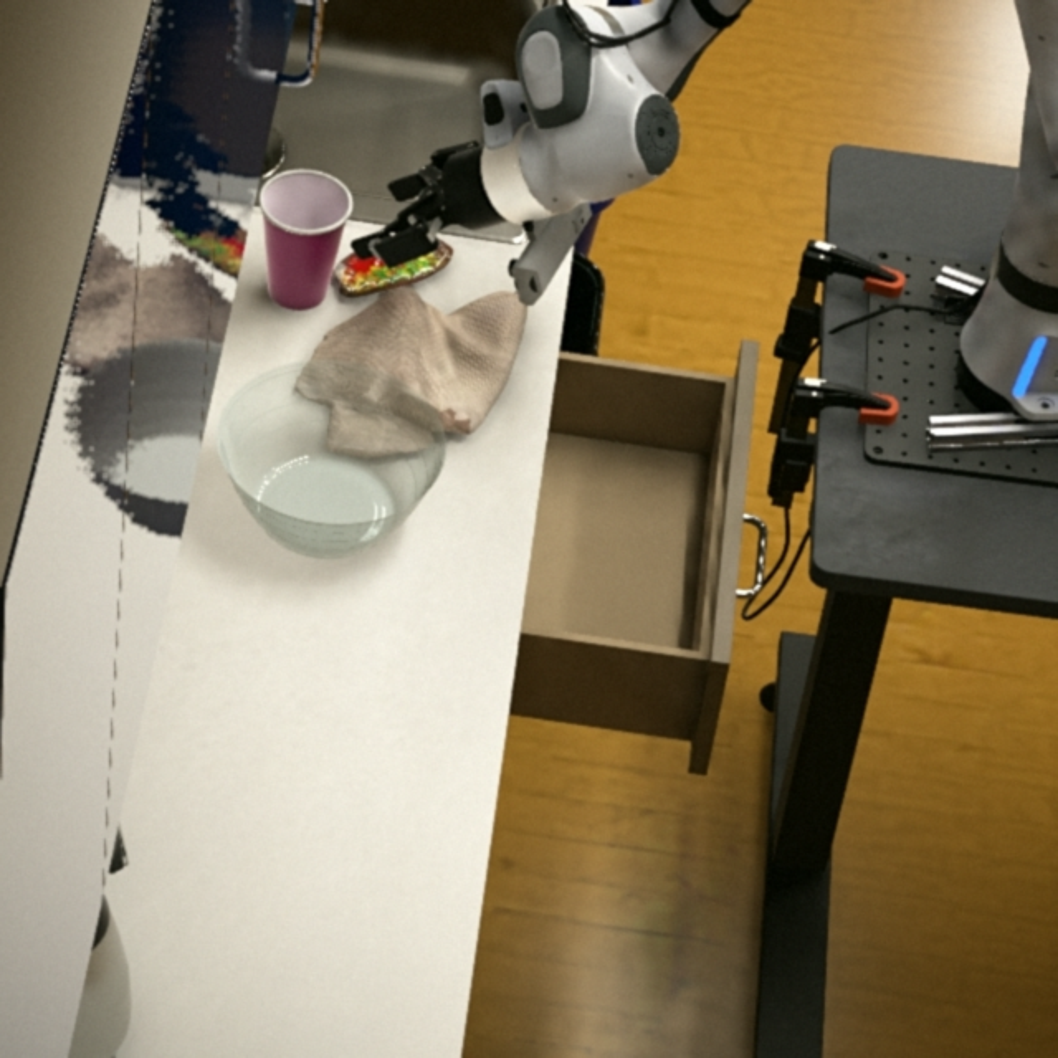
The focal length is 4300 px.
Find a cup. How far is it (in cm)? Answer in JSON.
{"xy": [318, 214], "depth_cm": 411.8}
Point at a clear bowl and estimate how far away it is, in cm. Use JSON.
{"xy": [354, 424], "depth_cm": 397.9}
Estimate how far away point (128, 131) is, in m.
2.301
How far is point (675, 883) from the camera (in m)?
4.808
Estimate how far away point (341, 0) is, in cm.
454.1
